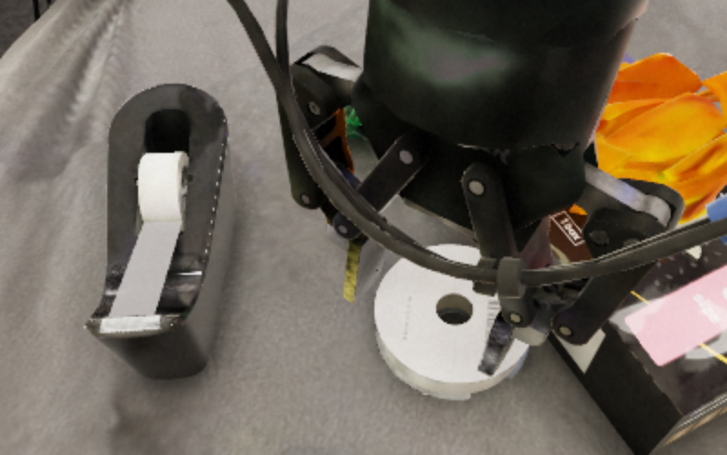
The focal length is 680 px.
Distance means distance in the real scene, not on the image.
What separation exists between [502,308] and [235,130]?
0.27 metres

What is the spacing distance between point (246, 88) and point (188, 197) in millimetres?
154

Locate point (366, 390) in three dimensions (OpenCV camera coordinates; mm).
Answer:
(1, 82, 345)

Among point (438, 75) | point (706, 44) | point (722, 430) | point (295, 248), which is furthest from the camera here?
point (706, 44)

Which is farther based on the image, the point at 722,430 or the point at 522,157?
the point at 722,430

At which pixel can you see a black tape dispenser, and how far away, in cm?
(160,323), 29.4 cm

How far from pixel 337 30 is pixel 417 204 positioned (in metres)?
0.32

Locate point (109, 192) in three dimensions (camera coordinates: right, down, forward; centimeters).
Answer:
(-13.1, -1.8, 35.7)

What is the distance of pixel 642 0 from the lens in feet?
0.56

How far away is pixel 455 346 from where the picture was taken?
337 mm

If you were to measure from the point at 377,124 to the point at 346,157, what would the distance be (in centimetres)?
4.9

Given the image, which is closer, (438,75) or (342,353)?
(438,75)

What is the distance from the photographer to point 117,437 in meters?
0.33

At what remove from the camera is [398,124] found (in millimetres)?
225

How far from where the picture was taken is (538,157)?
202 mm

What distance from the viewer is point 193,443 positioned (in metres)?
0.33

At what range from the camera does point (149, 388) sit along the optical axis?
34.7 centimetres

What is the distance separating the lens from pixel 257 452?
12.80 inches
